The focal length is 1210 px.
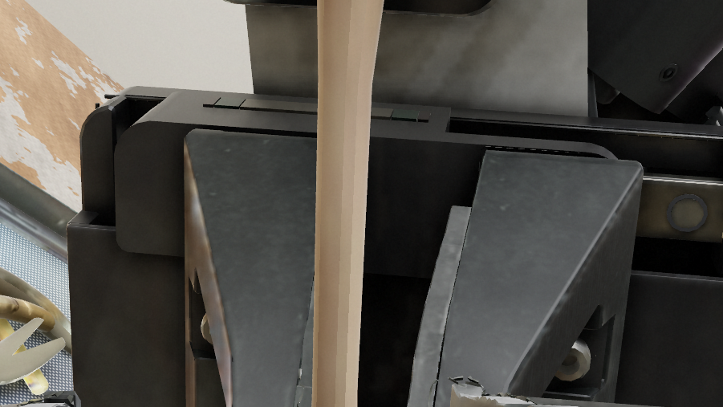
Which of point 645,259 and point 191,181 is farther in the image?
point 645,259

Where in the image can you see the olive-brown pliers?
(6, 299)

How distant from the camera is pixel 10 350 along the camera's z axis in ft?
1.645

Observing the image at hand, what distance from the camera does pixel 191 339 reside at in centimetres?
16.8

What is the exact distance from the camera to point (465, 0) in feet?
0.514

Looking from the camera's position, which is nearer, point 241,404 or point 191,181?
point 241,404

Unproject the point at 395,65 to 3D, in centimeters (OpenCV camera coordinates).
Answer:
(0.5, -2.1, 18.8)

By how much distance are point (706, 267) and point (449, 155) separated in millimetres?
48

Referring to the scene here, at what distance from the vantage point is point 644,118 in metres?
0.286

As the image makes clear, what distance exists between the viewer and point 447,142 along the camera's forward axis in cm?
16.5

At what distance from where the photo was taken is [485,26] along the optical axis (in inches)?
7.26

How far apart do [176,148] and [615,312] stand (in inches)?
2.52

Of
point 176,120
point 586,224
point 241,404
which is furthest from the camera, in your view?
point 176,120

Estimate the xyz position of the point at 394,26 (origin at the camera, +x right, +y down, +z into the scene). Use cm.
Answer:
(0.5, -2.7, 18.6)

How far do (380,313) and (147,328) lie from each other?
3.6 cm

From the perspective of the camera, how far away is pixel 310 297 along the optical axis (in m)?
0.137

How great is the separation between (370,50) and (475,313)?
0.050 m

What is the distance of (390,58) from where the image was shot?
18.8 cm
